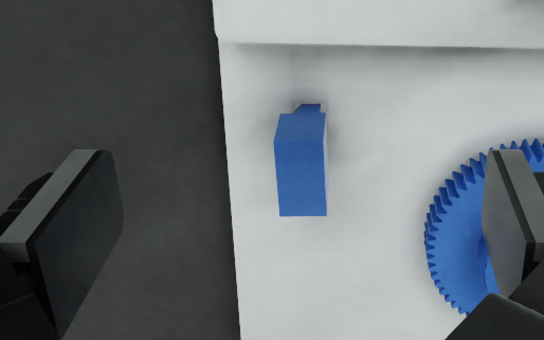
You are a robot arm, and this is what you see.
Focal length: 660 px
> Please compute the straight-line distance between pixel <228, 45> and the blue angular block at pixel <293, 179>.
a) 27 centimetres
b) 15 centimetres
c) 8 centimetres
d) 4 centimetres
d)
> I want to know how far the blue angular block at pixel <293, 179> is from the camera.
a) 27 centimetres
b) 16 centimetres
c) 10 centimetres
b)
> In this picture, how far from the camera is pixel <76, 164>?
a) 14 centimetres
b) 22 centimetres
a)
> From this vantage point, how far off is pixel <291, 183>?
a) 16 centimetres
b) 11 centimetres
a)
